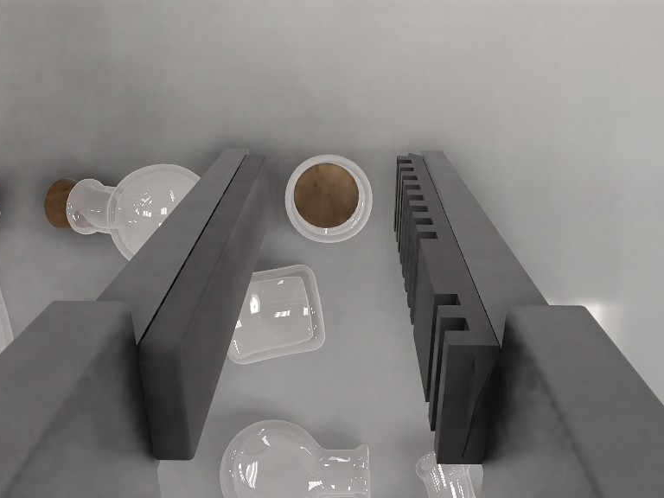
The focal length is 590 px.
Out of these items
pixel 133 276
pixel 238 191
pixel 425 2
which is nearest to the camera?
pixel 133 276

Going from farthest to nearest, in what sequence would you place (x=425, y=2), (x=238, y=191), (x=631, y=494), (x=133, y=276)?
(x=425, y=2) > (x=238, y=191) > (x=133, y=276) > (x=631, y=494)

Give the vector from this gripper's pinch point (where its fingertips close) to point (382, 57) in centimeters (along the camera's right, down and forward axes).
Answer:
(0.9, -2.5, 1.3)

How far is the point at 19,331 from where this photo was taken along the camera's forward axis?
113 mm

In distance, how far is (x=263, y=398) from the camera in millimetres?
113

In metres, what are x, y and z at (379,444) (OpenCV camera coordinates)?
(0.009, 0.037, 0.113)

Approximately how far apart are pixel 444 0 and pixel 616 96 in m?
0.04

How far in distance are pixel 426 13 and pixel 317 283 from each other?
0.05 meters

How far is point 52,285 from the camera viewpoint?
112 mm

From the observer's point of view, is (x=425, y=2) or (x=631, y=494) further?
(x=425, y=2)

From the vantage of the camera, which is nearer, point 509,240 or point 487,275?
point 487,275

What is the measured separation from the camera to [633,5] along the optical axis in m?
0.11

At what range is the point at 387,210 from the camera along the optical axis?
0.11 meters

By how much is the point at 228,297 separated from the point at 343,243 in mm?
49

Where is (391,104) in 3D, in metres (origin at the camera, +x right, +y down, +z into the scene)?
(0.011, -0.027, 0.109)

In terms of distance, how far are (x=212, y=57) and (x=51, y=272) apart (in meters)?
0.05

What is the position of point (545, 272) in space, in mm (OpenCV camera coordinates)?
(40, 4, 110)

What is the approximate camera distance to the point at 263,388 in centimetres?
11.3

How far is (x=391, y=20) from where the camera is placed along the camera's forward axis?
0.356 ft

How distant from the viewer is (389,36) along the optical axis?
109 mm

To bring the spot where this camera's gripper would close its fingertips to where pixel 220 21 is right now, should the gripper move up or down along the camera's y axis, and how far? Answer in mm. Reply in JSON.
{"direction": "up", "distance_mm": 32}

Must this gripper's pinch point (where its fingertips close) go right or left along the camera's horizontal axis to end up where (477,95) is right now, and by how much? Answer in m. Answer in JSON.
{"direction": "right", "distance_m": 0.027}

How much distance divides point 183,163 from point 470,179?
0.175ft

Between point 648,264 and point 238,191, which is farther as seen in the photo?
point 648,264

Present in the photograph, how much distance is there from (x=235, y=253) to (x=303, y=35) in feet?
0.19

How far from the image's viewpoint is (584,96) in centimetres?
10.8

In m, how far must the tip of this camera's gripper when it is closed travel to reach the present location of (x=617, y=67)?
0.06
